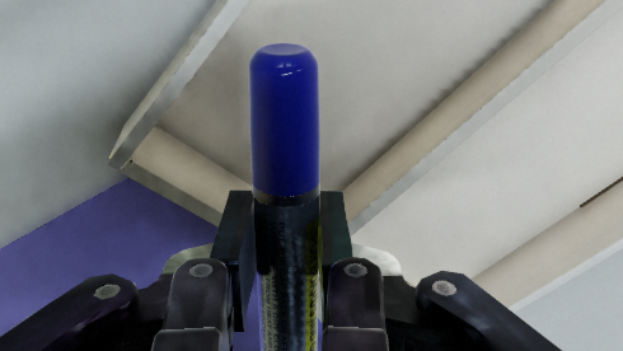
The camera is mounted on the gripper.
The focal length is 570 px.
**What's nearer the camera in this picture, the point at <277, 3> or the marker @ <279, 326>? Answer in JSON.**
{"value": "marker @ <279, 326>"}

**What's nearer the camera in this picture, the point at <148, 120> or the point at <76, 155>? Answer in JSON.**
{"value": "point at <148, 120>"}

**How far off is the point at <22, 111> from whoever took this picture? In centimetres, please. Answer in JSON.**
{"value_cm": 22.4}

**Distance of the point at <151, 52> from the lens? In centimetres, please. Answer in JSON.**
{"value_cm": 20.9}

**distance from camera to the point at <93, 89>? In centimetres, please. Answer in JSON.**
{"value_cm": 21.8}

